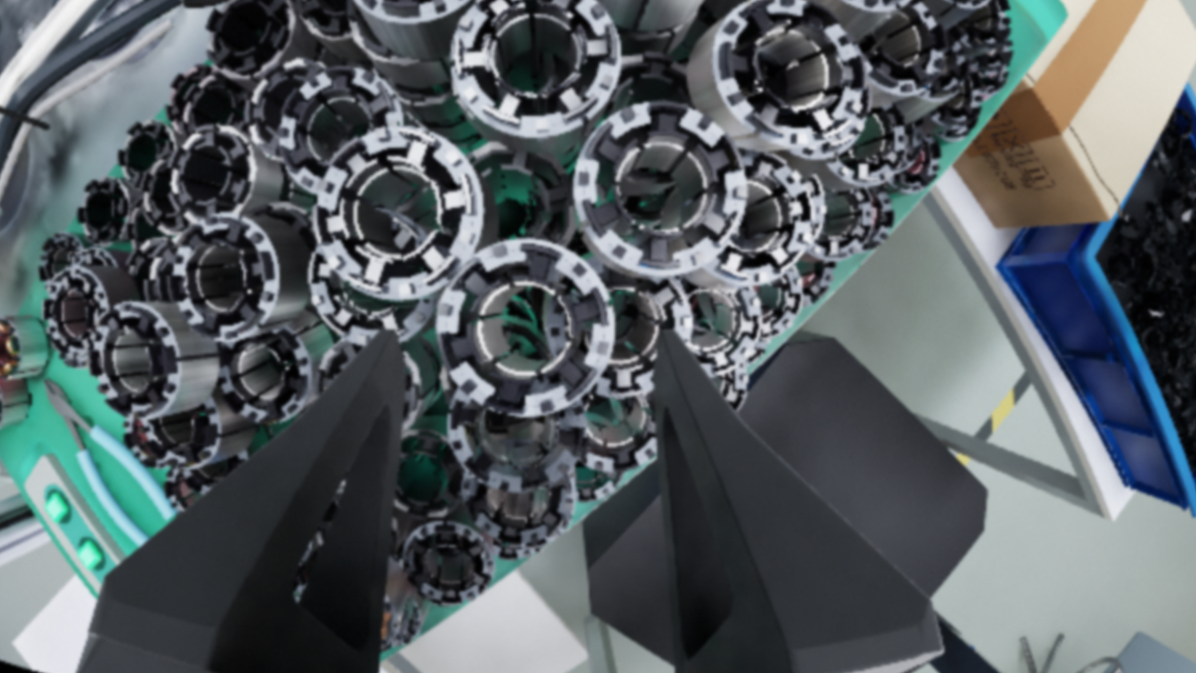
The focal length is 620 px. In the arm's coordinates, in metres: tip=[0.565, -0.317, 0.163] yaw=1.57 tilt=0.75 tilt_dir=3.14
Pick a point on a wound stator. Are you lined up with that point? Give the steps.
Wound stator: pixel (2, 408)
Spot straight below the gripper: (543, 306)
Gap right in the image: about -0.322 m
Gap up in the image: about -0.070 m
Image right, in the arm's axes = (cos(yaw), sin(yaw)) = (cos(1.57), sin(1.57)) = (0.001, 1.000)
Image up, in the arm's axes = (-sin(yaw), cos(yaw)) = (-1.000, 0.001)
Move = gap right * image right + gap up * image up = -0.322 * (0.001, 1.000) + (-0.070) * (-1.000, 0.001) = (0.070, -0.322) m
New position = tip + move = (0.565, -0.317) + (0.070, -0.322) = (0.635, -0.639) m
Distance to move = sqrt(0.070^2 + (-0.322)^2) = 0.330 m
Lined up (within 0.02 m)? 0.330 >= 0.02, so no
